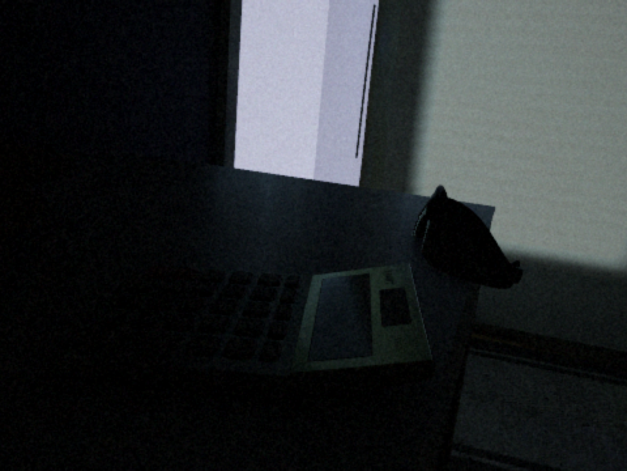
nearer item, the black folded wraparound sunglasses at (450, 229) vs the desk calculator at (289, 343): desk calculator
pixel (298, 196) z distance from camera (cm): 52.9
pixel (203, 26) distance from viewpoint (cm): 89.2
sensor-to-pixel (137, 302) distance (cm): 24.5
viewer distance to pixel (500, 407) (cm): 158.0
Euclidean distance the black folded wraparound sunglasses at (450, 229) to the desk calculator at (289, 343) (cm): 17.2
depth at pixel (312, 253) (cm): 37.6
